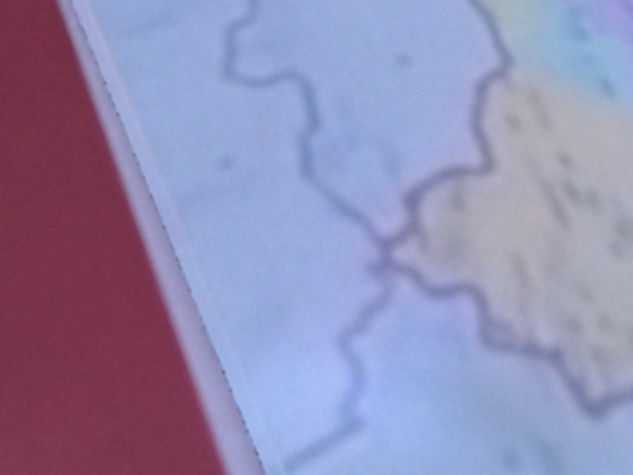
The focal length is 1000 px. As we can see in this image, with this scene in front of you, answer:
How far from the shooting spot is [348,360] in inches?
5.76

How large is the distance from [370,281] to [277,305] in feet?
0.049

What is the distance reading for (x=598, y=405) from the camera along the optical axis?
0.148 m

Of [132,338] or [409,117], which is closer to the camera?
[132,338]

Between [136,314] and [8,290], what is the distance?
1.9 cm

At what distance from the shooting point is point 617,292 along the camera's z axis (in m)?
0.159

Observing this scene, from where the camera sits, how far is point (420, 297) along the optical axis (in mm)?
153

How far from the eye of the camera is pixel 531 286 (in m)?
0.157

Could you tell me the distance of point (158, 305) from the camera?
14.8 cm

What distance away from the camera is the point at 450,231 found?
0.527 feet

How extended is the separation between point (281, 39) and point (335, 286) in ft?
0.166

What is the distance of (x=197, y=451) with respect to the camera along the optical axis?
5.43 inches

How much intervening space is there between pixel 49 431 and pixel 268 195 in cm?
4.9

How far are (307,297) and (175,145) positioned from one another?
34mm

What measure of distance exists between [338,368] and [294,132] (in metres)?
0.042

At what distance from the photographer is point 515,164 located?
6.68 inches

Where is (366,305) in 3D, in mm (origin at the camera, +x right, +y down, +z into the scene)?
(7, 10, 151)

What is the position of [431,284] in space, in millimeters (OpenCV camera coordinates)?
(17, 7, 155)

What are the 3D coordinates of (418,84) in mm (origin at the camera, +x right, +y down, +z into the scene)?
(18, -27, 176)
